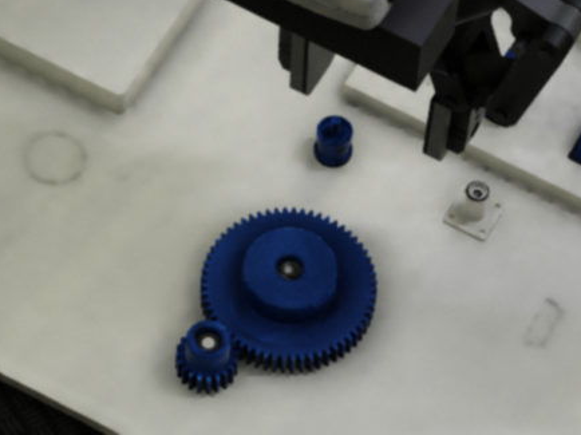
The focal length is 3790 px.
**Question:** Any idea how wide the large blue gear @ (242, 258) is?
**Answer:** 0.06 m

**Question:** For my lab report, what is the width of the small blue gear @ (224, 371)?
**Answer:** 0.02 m

**Question:** how far is the large blue gear @ (242, 258) from the small blue gear @ (224, 371) in real life
**Answer:** 0.05 m

